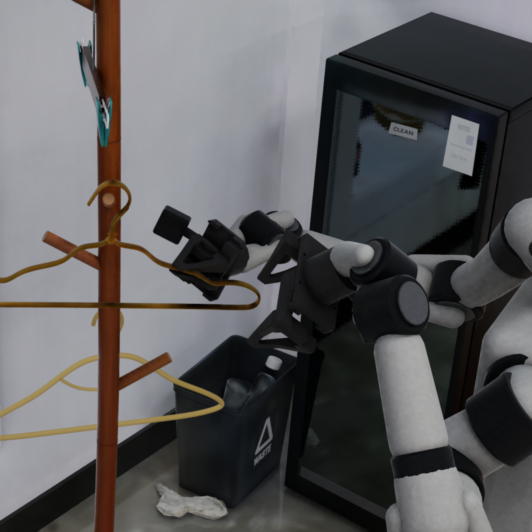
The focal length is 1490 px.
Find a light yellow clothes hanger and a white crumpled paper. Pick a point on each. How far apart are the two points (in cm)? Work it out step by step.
Light yellow clothes hanger: pixel (219, 399), depth ≈ 238.3 cm
White crumpled paper: pixel (175, 505), depth ≈ 325.8 cm
Offset across the image ≈ 33.3 cm
Depth offset = 325.8 - 238.3 = 87.5 cm
Straight-line distance = sqrt(offset across the image^2 + depth offset^2) = sqrt(33.3^2 + 87.5^2) = 93.6 cm
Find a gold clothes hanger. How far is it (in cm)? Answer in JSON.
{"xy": [123, 210], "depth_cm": 198.4}
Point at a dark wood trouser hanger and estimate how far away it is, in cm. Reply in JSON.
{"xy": [103, 109], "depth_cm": 190.7}
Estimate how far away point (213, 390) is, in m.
3.381
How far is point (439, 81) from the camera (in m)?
2.802
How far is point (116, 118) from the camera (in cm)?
201.8
